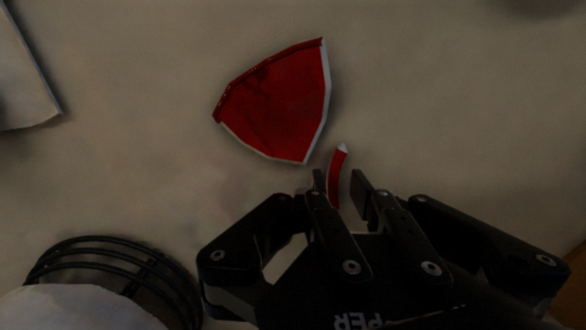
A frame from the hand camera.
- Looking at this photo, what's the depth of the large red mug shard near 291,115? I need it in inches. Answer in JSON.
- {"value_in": 6.3}
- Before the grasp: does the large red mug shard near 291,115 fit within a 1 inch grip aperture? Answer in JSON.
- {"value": false}
